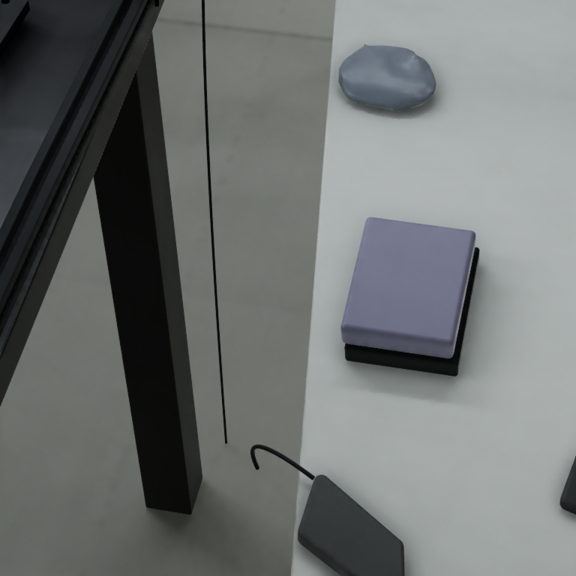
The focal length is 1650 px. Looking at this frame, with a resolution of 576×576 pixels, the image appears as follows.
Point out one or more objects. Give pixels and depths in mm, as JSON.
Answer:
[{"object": "power adapter", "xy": [326, 515], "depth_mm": 847}, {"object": "box", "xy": [430, 262], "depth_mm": 942}]

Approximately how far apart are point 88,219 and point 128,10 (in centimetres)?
95.1

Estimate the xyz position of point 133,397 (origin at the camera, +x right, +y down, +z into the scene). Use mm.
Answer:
(-149, 106, 1596)

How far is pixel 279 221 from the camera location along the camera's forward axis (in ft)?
6.616

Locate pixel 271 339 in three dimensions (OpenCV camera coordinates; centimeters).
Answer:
(-1.9, 5.9, 188.8)

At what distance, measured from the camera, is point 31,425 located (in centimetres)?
181.3

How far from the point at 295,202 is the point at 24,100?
99.0cm

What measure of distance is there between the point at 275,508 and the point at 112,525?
0.172m

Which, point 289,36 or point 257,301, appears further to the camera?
point 289,36

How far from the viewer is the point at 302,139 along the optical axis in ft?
6.942

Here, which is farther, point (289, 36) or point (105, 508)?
point (289, 36)

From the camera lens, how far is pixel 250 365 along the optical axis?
73.31 inches

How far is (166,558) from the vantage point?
169.1 cm

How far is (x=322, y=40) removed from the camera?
225.2cm

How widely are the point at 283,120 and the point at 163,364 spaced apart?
26.45 inches

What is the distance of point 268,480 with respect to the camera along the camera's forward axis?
175.3 cm

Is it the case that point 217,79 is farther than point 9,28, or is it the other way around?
point 217,79

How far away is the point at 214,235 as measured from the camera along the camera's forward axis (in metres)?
2.003
